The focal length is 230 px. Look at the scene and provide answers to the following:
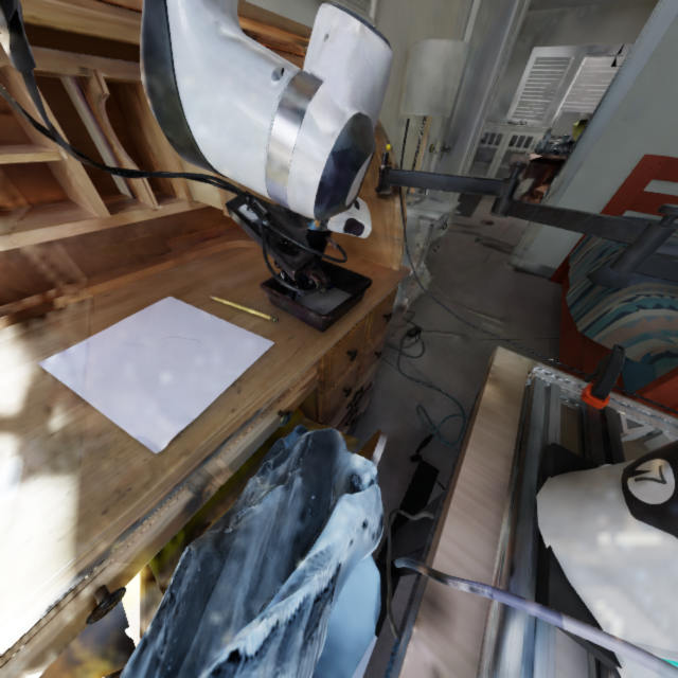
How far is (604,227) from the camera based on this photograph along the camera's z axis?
0.307 m

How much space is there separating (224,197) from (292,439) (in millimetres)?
439

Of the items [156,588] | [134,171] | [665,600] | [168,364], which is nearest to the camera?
[665,600]

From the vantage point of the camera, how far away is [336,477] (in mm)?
268

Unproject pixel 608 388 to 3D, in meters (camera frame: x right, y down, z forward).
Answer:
(0.406, 0.074, 0.350)

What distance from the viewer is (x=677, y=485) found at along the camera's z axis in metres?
0.153

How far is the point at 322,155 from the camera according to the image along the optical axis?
0.174 m

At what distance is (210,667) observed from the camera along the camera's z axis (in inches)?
5.46

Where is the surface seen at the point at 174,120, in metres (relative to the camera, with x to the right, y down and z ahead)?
(-0.125, -0.165, 0.176)

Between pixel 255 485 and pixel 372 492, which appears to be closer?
pixel 372 492

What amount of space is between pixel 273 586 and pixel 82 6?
65.8 cm

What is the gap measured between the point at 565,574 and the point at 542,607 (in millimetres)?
101

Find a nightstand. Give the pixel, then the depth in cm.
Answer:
(440, 228), 146.0 cm

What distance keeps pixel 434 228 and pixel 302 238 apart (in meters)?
1.329

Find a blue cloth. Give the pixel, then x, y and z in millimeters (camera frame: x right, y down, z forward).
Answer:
[273,573], at (-65, 233, 231)

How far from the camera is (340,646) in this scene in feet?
0.864

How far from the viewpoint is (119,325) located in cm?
42.4

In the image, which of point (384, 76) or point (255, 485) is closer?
point (384, 76)

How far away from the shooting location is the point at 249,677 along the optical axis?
0.131 m

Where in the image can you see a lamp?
[422, 99]
